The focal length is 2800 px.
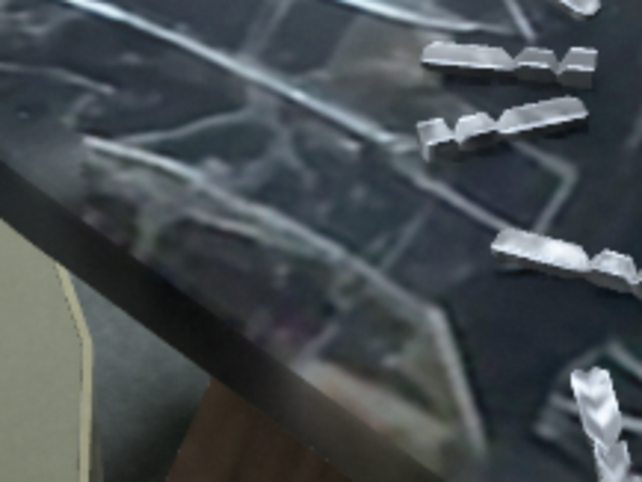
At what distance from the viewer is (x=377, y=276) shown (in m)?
0.245

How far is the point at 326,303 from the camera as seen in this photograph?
9.55 inches

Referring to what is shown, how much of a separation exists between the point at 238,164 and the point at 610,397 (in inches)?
1.76

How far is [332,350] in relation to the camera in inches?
9.37

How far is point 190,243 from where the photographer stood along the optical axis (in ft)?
0.814

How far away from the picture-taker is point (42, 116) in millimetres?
261

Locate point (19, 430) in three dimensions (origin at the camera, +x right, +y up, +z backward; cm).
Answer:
(-8.9, -5.6, -82.3)

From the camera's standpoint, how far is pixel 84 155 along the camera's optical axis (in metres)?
0.257

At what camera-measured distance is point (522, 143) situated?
258 mm

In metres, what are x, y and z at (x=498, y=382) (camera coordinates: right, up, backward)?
(0.015, -0.012, -0.235)

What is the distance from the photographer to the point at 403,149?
258 mm

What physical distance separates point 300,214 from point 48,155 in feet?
0.081

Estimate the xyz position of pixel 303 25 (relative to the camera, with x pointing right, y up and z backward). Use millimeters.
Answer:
(-2, 21, -272)

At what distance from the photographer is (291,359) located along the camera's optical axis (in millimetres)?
238
